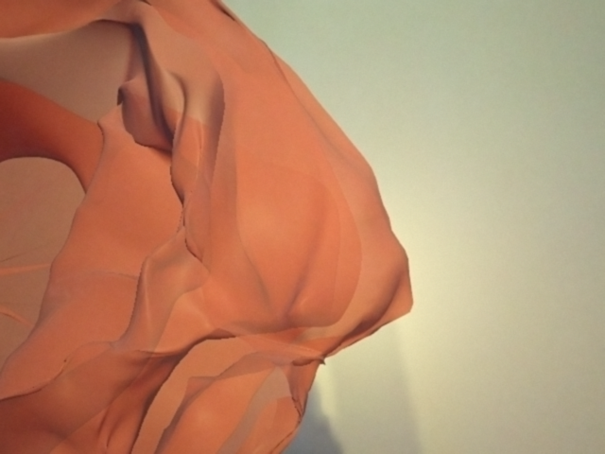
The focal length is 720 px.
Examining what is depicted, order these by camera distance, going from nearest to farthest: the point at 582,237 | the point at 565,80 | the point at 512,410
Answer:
the point at 512,410
the point at 582,237
the point at 565,80

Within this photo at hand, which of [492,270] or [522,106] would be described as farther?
[522,106]

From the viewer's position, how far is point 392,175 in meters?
0.25

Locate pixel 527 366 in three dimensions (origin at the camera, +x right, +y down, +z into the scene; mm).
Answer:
(71, 44, 226)

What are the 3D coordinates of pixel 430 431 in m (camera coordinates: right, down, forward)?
(0.039, 0.062, 0.218)

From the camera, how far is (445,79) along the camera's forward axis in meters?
0.27

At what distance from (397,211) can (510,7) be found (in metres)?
0.10

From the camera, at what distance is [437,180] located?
250 millimetres

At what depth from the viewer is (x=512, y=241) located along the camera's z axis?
242 millimetres

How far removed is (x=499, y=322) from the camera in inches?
9.11

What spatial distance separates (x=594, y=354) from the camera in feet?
0.75

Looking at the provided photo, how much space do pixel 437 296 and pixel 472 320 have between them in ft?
0.04

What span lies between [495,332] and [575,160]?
0.07 metres

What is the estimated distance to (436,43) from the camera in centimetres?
27.1

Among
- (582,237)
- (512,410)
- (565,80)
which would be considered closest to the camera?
(512,410)

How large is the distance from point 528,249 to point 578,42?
8.8 centimetres

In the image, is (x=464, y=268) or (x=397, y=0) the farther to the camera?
(x=397, y=0)

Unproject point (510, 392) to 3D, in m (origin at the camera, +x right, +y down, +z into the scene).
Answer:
(0.065, 0.051, 0.223)

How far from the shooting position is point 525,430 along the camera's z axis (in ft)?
0.72

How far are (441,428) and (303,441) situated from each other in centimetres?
4.2

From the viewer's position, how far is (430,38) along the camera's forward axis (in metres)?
0.27

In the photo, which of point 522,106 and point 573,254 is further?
point 522,106

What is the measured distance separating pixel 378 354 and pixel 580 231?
0.269 feet
